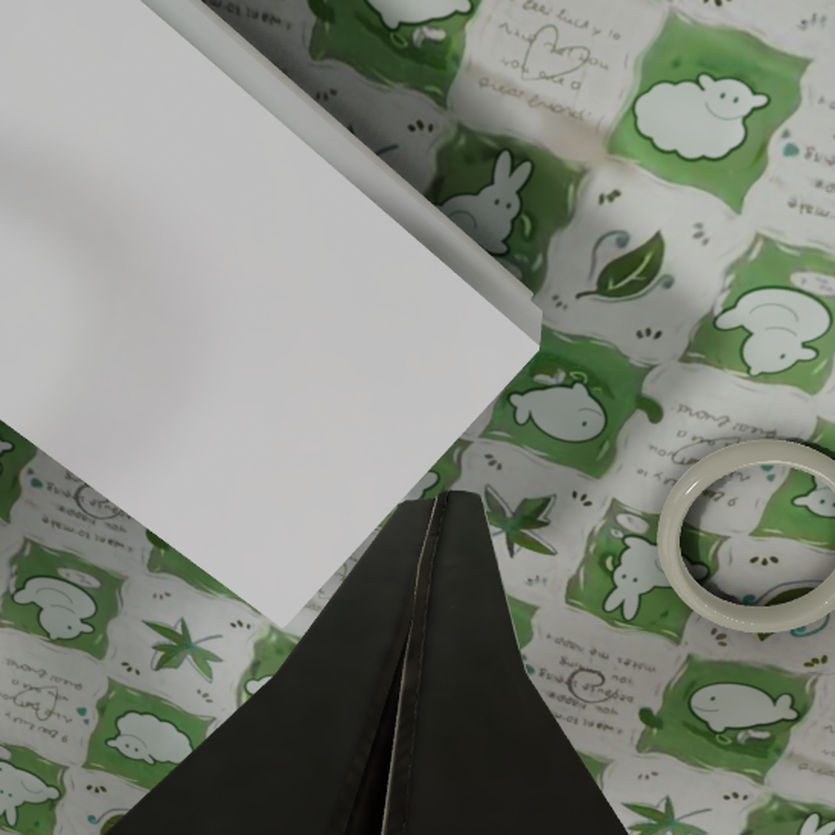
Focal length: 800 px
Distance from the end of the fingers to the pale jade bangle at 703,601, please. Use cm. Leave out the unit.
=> 20.0
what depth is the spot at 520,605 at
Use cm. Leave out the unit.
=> 29.4
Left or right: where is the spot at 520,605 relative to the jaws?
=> right
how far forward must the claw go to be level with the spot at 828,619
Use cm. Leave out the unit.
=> 11.2
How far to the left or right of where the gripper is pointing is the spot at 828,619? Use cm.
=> right: 12.0
